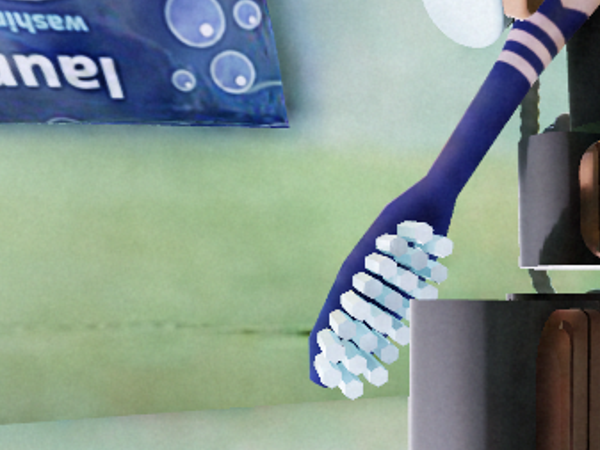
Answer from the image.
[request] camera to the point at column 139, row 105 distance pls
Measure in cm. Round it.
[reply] 25cm or so.
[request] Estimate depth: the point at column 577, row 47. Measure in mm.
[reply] Somewhere near 91mm.
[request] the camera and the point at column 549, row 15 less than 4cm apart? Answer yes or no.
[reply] No
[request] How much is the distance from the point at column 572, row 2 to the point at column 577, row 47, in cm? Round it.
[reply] They're about 1cm apart.
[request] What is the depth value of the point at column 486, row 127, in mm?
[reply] Around 85mm.
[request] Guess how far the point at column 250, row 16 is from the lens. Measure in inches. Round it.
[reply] Depth: 9in.
